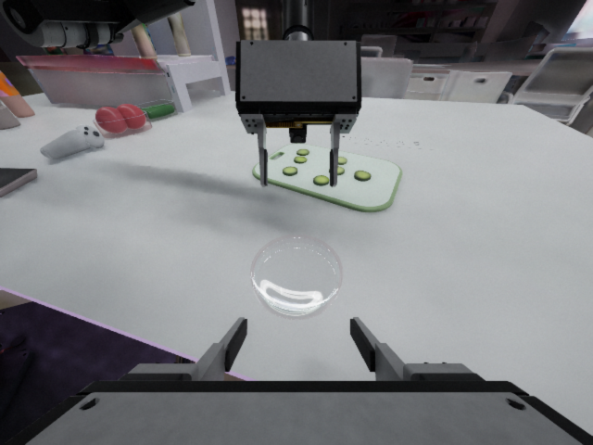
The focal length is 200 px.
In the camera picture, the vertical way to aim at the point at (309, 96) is up.
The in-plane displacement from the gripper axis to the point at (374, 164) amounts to 170 mm to the right and 223 mm up.
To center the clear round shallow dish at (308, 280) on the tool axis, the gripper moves 11 mm to the right and 23 mm up.
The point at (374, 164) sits 393 mm from the gripper's fingertips.
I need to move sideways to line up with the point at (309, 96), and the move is 14 mm to the right.
